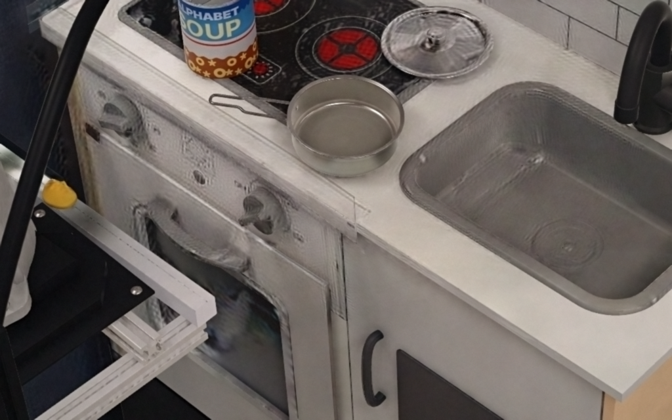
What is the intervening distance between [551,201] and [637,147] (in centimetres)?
9.3

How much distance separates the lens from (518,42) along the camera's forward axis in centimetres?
159.1

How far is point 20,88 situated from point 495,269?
2.196 feet

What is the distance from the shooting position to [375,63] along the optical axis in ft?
5.162

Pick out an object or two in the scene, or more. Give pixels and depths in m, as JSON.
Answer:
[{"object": "silver pot lid", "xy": [468, 44], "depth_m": 1.582}, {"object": "round metal container", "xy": [323, 113], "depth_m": 1.524}, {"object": "stove knob", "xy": [120, 119], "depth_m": 1.625}]

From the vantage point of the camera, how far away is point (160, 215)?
1.669 metres

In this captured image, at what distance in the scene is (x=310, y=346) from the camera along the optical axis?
5.328ft

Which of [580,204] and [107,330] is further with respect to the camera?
[580,204]

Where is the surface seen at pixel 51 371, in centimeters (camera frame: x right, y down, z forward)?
(-32.7, 18.5, 209.3)

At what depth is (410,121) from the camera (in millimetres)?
1526

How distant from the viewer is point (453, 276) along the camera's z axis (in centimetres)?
139.7

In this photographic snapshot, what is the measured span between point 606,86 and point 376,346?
0.967 ft

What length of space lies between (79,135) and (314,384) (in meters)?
0.334

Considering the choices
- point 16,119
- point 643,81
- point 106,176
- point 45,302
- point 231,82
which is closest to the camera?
point 45,302

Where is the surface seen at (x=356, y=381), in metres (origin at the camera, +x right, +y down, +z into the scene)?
(0.018, 0.152, 1.610)

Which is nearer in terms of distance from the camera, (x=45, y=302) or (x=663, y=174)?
(x=45, y=302)

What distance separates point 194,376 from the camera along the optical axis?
184.5 centimetres

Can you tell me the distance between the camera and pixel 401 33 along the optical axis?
159.8 centimetres
